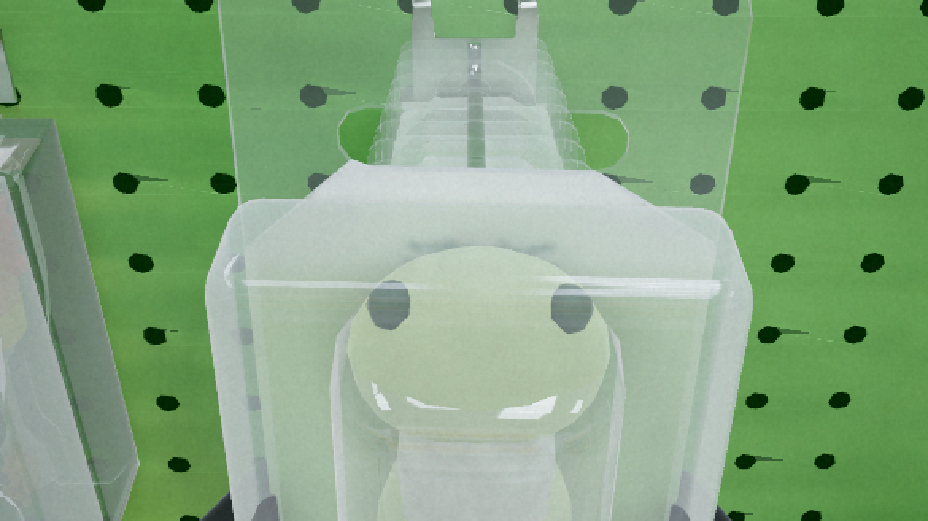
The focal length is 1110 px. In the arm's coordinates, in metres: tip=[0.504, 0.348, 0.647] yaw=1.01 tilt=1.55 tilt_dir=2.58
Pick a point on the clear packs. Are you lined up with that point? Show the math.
Clear packs: pixel (43, 197)
Spot straight below the gripper: below the image
Offset right in the image ≈ -0.107 m
Offset up in the image ≈ 0.149 m
Image right, in the arm's axes = (cos(yaw), sin(yaw)) = (cos(1.01), sin(1.01)) = (0.532, 0.847)
Image up, in the arm's axes = (-sin(yaw), cos(yaw)) = (-0.847, 0.532)
Move = offset right × image right + offset up × image up = -0.107 × (0.532, 0.847) + 0.149 × (-0.847, 0.532) = (-0.183, -0.011) m
Goal = tip + move = (0.504, 0.348) + (-0.183, -0.011) = (0.321, 0.337) m
Length of the move = √((-0.183)² + (-0.011)²) = 0.183 m
Lined up (within 0.02 m)? 0.183 ≥ 0.02, so no
